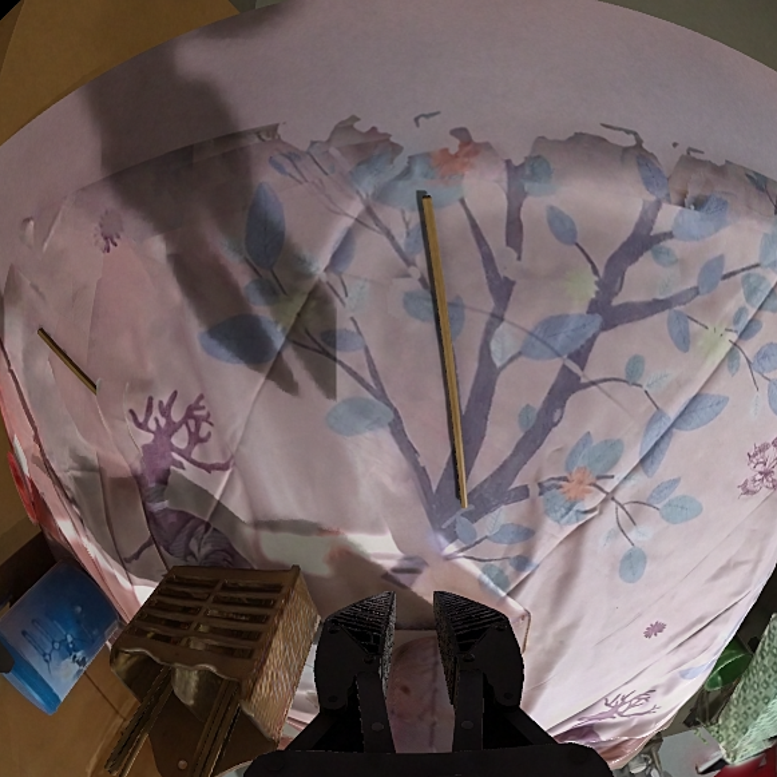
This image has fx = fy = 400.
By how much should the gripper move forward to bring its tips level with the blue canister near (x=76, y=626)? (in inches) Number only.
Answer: 4.3
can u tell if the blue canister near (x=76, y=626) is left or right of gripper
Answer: left
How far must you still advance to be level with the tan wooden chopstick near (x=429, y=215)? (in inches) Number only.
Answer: 1.2
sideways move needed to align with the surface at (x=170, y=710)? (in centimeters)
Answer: left by 20.2
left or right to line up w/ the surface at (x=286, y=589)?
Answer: left
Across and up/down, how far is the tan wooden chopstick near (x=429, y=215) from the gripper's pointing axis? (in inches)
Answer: right by 0.4, then up by 8.3
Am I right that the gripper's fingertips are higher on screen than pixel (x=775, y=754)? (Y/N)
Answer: Y.
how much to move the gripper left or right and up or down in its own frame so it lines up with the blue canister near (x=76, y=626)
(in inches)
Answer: left by 15.6, then down by 6.1
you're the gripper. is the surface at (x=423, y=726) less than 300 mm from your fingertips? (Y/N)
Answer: Y.
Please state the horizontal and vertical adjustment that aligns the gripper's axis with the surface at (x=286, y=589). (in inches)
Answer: left by 3.9, then down by 1.8
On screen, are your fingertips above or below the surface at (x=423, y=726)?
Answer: Above.
